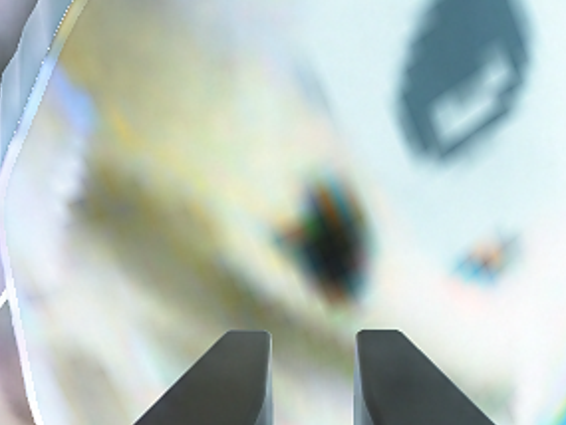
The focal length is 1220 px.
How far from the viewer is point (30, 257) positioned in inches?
5.38

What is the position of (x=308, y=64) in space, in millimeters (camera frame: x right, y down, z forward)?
(3, -16, 128)

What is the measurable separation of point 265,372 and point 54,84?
0.161ft

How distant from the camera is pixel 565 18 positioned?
0.126 metres

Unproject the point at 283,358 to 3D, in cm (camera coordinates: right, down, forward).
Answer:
(0.0, 1.6, 13.2)

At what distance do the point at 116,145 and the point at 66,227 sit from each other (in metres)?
0.011

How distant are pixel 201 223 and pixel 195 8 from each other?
2.3 cm

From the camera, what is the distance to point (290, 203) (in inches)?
5.10

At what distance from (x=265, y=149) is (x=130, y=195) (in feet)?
0.052

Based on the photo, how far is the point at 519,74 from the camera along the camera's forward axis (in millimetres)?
128

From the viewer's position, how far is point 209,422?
0.090 metres

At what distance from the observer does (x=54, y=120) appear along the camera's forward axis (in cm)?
13.4

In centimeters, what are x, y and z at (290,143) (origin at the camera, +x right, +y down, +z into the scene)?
(0.1, -0.7, 12.9)

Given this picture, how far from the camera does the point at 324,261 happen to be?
130 millimetres

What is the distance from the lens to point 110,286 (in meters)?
0.135

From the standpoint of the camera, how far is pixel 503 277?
13.1 cm
